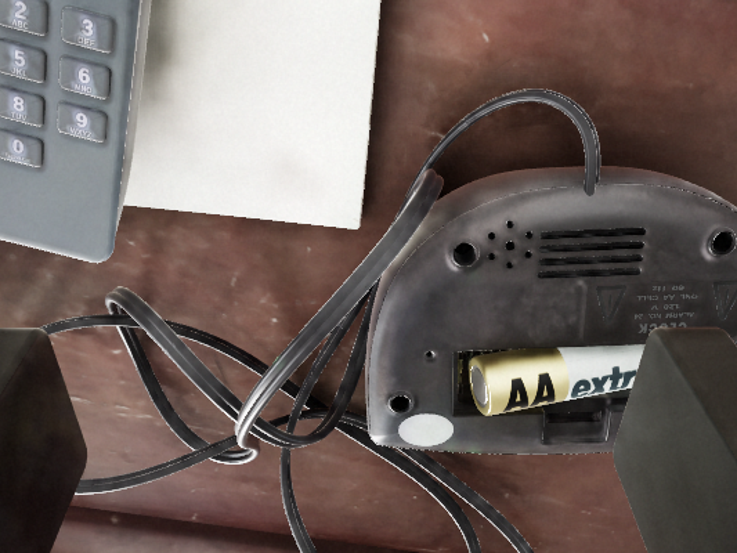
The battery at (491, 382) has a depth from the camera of 6 inches.
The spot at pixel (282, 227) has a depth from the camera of 7 inches.
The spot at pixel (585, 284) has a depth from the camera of 6 inches.
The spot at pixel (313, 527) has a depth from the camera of 10 inches.
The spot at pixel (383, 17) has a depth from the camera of 6 inches.
